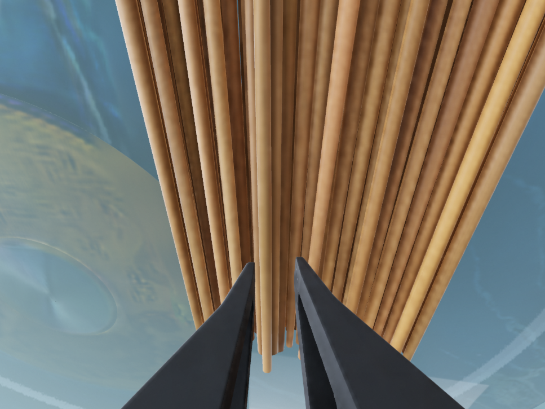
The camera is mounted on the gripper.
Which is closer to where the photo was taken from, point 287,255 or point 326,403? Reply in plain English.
Point 326,403 is in front.

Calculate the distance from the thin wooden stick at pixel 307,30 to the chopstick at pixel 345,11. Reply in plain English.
Approximately 15 mm.

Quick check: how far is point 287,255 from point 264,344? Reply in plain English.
The distance is about 72 mm.

